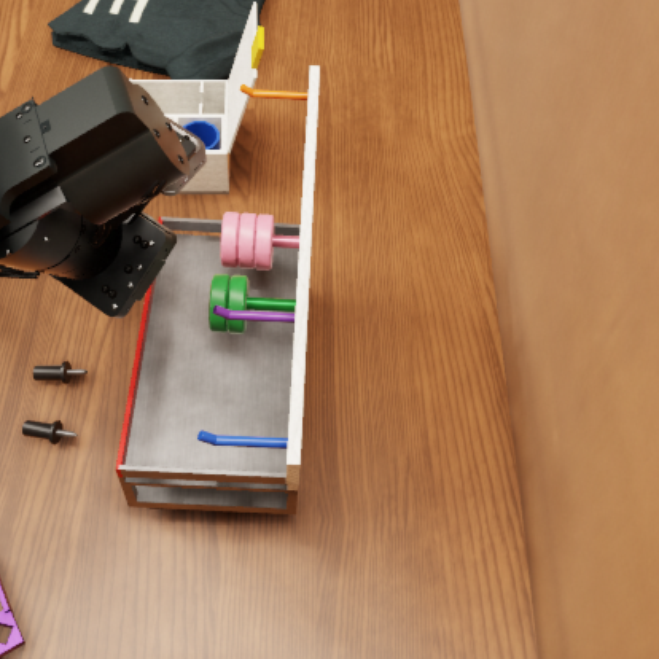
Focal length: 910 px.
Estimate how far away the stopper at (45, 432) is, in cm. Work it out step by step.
Actual size ≈ 4.7 cm
Edge pixels: (22, 432), (76, 432)
Size in pixels = 76 − 22 = 54 px
Distance from the camera = focal length × actual size ÷ size in pixels = 910 × 4.7 ÷ 54 = 79.2 cm
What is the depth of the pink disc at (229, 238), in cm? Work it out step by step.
Actual size ≈ 4.6 cm
Edge pixels: (228, 267), (230, 211)
Size in pixels = √((230 − 228)² + (267 − 211)²) = 56 px
Distance from the camera = focal length × actual size ÷ size in pixels = 910 × 4.6 ÷ 56 = 74.8 cm
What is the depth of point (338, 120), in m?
1.038
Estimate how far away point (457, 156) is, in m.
1.015
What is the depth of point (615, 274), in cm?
58.1
